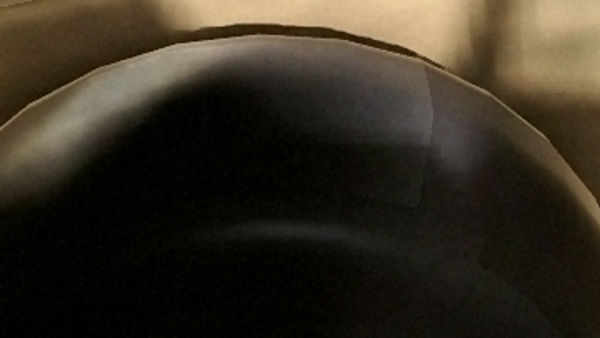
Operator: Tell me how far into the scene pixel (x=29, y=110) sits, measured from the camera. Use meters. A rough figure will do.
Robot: 0.15
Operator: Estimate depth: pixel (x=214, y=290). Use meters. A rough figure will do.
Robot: 0.14
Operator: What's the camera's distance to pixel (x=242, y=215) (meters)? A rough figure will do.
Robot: 0.13
